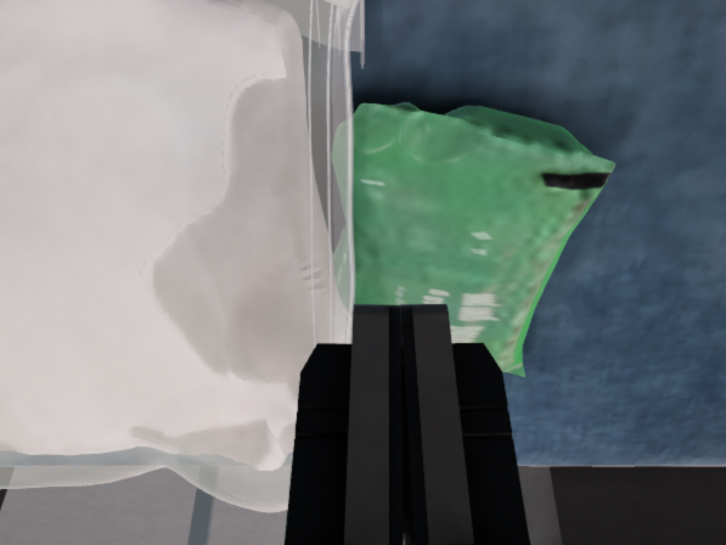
### Range to point (68, 243)? Report lengths in centimetres.
Estimated at 19 centimetres.

### At what distance from the camera does the white plastic bag at pixel (270, 309) appear? Report lengths in centimetres.
Maybe 20 centimetres.

### I want to know how far point (472, 533) is from the camera. Report lengths in centimetres.
The depth is 10 centimetres.

### Quick one: depth of point (79, 63)? Report lengths in centimetres.
Roughly 17 centimetres from the viewpoint.

### How far apart, point to point, are the white plastic bag at pixel (270, 309) and point (344, 516)? Report lengths in centimetres.
About 10 centimetres apart.

